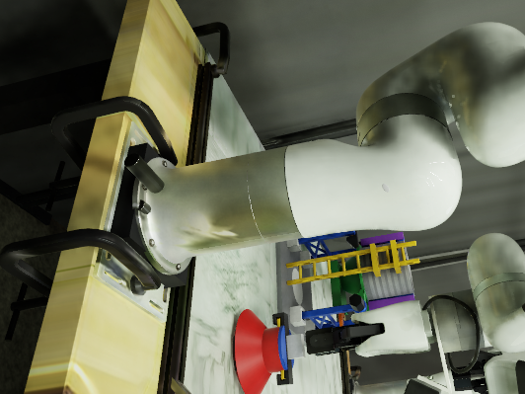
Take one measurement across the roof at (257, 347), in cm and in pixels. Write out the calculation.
Real size ~ 11.1 cm
Edges: (255, 314), (261, 393)
Apparent size = sqrt((261 - 255)**2 + (393 - 314)**2) = 79 px
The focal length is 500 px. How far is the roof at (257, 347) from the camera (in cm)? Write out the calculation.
Depth = focal length * real size / apparent size = 500 * 11.1 / 79 = 70.3 cm
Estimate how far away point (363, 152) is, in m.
0.47
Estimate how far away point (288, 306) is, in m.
0.96
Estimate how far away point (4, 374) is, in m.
1.22
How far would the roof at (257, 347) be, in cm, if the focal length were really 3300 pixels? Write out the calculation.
Depth = focal length * real size / apparent size = 3300 * 11.1 / 79 = 463.7 cm
